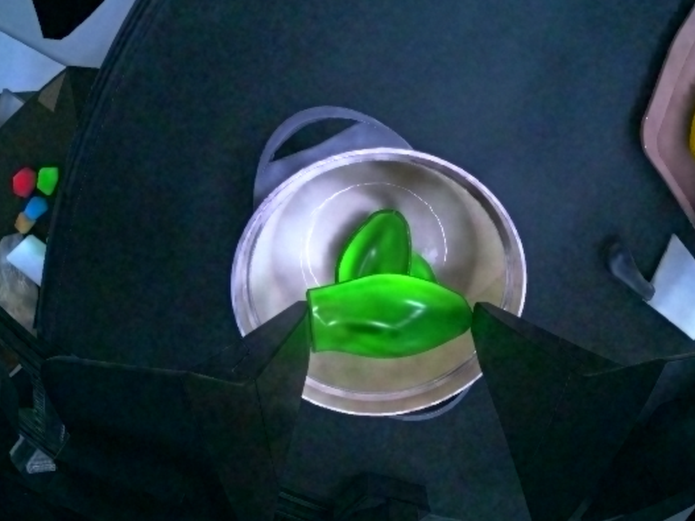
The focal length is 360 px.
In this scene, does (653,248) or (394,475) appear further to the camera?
(394,475)

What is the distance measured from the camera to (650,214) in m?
0.174

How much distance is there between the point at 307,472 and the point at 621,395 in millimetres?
277

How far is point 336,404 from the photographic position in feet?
0.513

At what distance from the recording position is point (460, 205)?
169 mm

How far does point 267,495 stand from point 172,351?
0.184 metres

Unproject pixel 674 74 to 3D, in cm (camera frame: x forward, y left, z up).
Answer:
(12.9, -18.7, 11.2)

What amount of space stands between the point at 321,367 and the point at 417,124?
0.126 m

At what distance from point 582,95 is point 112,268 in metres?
0.294

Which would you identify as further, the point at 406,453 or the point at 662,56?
the point at 406,453

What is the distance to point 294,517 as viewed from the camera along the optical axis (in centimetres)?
26.5

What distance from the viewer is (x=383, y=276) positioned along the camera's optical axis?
10.6 centimetres

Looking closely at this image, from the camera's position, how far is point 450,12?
0.471 feet

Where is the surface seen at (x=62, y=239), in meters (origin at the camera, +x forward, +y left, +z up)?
(0.193, 0.192, 0.017)

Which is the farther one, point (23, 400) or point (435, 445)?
point (23, 400)

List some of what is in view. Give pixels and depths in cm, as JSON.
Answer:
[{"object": "green leaf", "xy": [372, 325], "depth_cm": 10.5}, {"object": "toy cleaver", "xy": [677, 271], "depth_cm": 18.1}]

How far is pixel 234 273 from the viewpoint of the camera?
0.427 feet

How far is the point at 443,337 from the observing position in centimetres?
11.1
